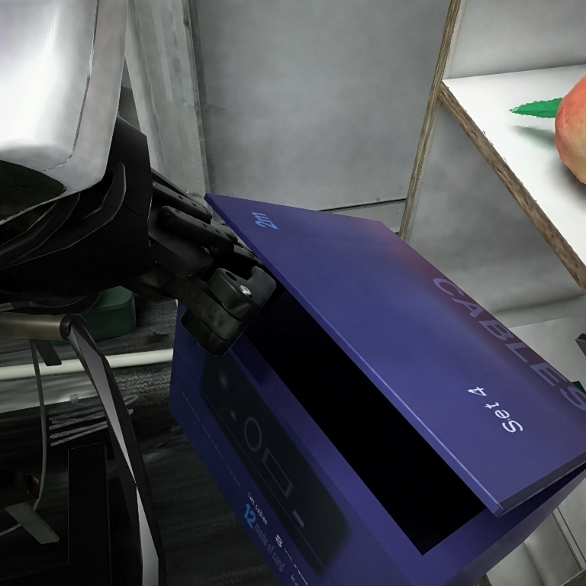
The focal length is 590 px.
- What's the distance from my viewpoint to the spot at 75,565, in inches?
- 43.7 in
- What's the distance from my viewpoint to the spot at 563,399, in inches?
- 10.4 in
- What's the distance from my viewpoint to the spot at 182,21, in inches?
- 48.4 in
